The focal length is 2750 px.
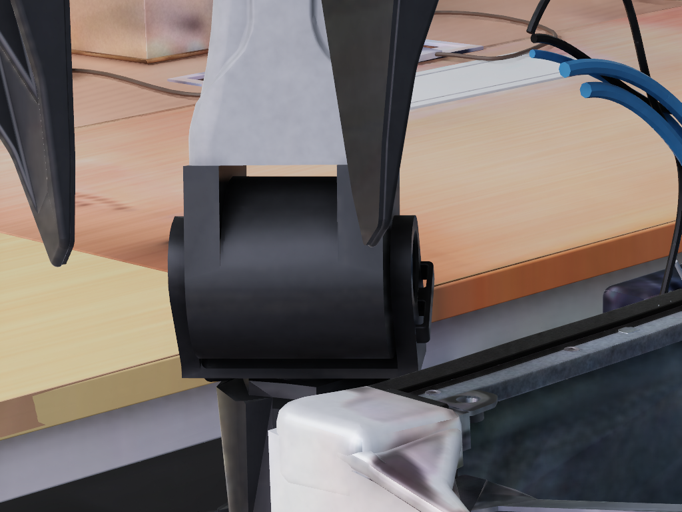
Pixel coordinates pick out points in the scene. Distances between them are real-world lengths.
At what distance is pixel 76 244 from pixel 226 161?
3.167 feet

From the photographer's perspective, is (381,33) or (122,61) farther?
(122,61)

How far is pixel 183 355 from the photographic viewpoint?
94.3cm

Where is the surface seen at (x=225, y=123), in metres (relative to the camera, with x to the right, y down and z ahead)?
(-0.038, -0.044, 0.905)

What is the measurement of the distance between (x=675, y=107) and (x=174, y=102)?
1.155 metres

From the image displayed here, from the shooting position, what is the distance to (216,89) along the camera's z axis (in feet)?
2.969

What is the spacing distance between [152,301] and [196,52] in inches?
35.54

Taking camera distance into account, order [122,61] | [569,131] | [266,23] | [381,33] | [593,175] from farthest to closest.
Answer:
[122,61], [569,131], [593,175], [266,23], [381,33]

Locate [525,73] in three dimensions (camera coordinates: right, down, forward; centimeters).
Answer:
(16.2, -16.1, 242.1)

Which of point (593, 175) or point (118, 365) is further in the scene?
point (593, 175)

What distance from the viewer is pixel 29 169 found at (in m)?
0.600

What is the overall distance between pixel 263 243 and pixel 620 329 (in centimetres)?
21.0

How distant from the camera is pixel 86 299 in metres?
1.712

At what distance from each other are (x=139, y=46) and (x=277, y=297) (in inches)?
65.62

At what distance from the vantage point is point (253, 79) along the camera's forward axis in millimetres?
903

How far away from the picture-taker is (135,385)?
5.108ft

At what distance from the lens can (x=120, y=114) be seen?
2306mm

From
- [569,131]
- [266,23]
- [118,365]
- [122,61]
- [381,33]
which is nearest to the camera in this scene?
[381,33]

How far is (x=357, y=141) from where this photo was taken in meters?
0.623

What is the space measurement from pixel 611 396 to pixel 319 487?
11.6 centimetres

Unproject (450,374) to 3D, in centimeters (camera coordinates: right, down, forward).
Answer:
(2.7, 2.9, 68.3)

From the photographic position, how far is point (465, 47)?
100.47 inches

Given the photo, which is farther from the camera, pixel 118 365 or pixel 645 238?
pixel 645 238
